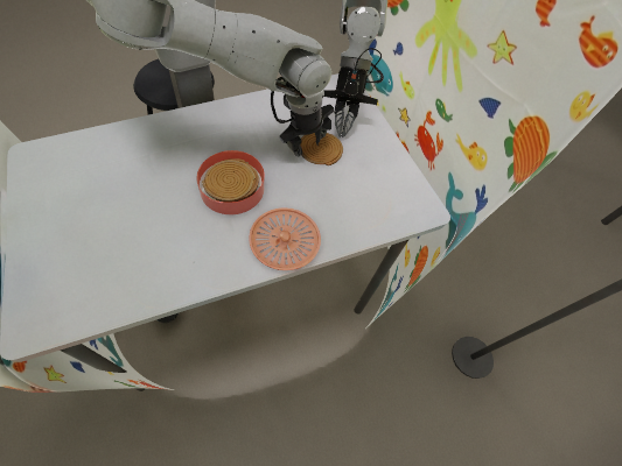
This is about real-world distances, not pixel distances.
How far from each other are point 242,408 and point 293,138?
3.230 feet

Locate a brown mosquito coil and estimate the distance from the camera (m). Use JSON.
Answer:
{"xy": [226, 182], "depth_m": 0.882}

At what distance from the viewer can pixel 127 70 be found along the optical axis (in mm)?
2183

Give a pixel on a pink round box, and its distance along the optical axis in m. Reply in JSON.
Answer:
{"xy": [239, 205], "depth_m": 0.858}

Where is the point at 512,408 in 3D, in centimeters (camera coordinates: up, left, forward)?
(-65.2, -74.5, 144.7)

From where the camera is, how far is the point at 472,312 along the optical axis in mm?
1625

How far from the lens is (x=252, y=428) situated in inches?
51.91

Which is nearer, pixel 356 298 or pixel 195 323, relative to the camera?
pixel 195 323

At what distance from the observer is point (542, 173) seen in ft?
6.81

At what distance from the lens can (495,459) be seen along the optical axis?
1.35m

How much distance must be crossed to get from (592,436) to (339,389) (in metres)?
0.93

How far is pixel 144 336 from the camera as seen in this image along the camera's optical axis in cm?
143.6

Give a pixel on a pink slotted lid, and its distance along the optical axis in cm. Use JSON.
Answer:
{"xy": [287, 239], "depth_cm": 84.2}

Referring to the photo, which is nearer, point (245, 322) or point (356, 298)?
point (245, 322)

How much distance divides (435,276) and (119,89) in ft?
6.40

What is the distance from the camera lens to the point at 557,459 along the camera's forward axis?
1.38m

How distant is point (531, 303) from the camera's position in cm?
167.5

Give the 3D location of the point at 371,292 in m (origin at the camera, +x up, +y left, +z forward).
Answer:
(-0.215, -0.214, 1.370)

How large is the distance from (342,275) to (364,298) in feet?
0.79

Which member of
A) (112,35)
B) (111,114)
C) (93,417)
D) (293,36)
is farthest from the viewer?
(111,114)
